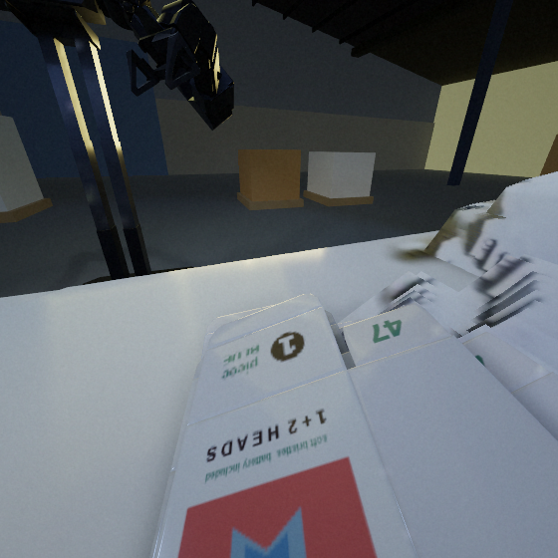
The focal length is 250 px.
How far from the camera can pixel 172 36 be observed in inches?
17.21

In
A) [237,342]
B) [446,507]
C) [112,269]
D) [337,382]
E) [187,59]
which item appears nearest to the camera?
[446,507]

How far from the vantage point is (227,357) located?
88 mm

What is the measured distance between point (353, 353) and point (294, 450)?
27 millimetres

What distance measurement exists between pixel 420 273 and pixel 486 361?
6.3 cm

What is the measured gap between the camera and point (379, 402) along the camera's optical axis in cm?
5.7

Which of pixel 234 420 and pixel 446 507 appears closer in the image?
pixel 446 507

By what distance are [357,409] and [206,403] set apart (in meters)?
0.044

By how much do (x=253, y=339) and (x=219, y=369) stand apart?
0.048 ft

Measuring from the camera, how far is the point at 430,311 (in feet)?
0.318

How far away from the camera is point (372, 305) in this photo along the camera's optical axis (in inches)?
4.82

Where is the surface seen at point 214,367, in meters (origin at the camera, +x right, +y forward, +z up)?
(-0.021, 0.087, -0.029)

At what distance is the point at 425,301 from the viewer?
101 mm

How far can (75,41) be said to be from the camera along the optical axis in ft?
2.549

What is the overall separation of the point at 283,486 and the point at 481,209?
253mm

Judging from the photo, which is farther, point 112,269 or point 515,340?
point 112,269

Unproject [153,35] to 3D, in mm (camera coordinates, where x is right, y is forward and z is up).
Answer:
(-241, 472, 472)

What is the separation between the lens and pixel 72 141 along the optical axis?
885 mm

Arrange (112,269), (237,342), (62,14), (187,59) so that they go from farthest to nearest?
(112,269)
(62,14)
(187,59)
(237,342)

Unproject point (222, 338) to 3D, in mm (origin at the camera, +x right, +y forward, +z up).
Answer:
(-21, 98, -22)

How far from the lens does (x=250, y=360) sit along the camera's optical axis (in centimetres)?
8.3

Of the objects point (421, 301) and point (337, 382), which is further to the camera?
point (421, 301)

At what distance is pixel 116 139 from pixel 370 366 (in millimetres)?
1217
